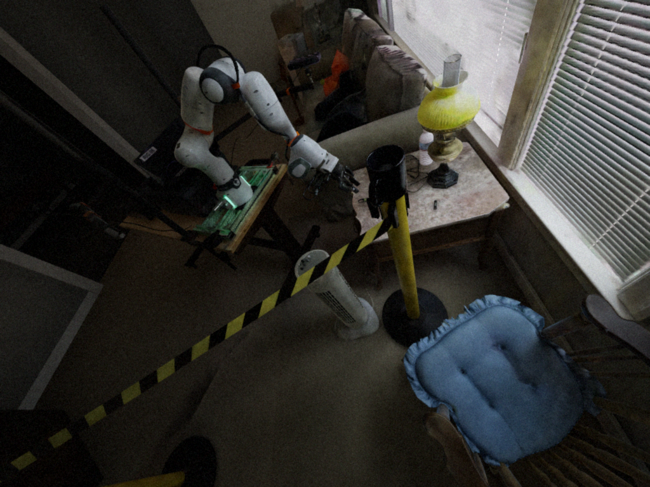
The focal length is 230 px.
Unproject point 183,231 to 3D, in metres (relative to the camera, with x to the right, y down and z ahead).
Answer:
(-0.760, -0.066, 1.256)

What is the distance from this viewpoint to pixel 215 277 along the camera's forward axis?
2.07 metres

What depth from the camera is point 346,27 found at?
2.01 m

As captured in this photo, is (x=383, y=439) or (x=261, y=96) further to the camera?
(x=383, y=439)

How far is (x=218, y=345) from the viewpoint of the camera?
1.68m

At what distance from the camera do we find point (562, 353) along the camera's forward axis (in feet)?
2.36

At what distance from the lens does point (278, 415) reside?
1.30 metres

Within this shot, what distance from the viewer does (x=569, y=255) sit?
2.672 ft

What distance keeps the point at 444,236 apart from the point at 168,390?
2004 mm

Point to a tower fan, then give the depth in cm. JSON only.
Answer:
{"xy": [342, 302], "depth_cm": 103.8}

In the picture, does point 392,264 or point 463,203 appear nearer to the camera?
point 463,203

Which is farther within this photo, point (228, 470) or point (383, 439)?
point (228, 470)

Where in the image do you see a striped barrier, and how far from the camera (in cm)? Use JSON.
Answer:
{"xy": [217, 336], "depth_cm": 56.8}

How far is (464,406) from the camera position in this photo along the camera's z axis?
2.393 ft

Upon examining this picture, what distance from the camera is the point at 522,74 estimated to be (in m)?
0.87

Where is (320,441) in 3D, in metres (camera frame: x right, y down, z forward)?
(-0.024, 0.992, 1.171)

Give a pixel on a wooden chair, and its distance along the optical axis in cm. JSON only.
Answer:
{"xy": [627, 332], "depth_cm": 54.1}

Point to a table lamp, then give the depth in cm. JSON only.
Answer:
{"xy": [450, 144], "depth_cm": 95.5}

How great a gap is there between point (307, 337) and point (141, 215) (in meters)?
1.34

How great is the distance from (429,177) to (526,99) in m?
0.42

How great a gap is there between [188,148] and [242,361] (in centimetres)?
131.0

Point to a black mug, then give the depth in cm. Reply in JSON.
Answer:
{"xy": [378, 165], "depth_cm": 54.9}

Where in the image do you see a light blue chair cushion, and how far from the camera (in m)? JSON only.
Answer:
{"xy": [524, 378], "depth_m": 0.726}
